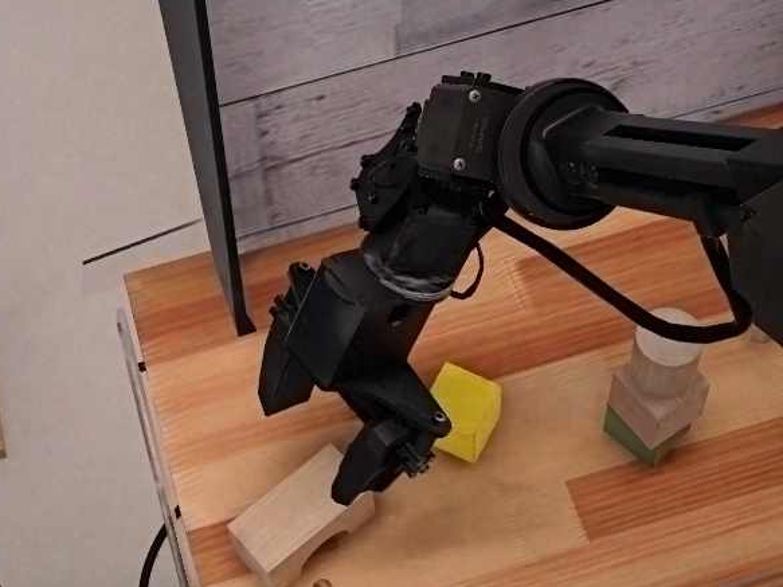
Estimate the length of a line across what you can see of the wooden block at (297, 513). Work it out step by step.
Real size ≈ 3.2 cm
Endpoints: (275, 486), (322, 543)
Size in pixels = √((322 − 275)² + (543 − 486)²) = 74 px
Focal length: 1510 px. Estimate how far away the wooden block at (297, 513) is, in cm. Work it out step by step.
Depth = focal length × real size ÷ size in pixels = 1510 × 3.2 ÷ 74 = 65.3 cm
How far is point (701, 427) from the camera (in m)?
0.698
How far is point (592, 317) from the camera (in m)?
0.736
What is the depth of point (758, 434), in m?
0.693
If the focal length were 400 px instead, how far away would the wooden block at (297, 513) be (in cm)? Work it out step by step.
Depth = focal length × real size ÷ size in pixels = 400 × 3.2 ÷ 74 = 17.3 cm
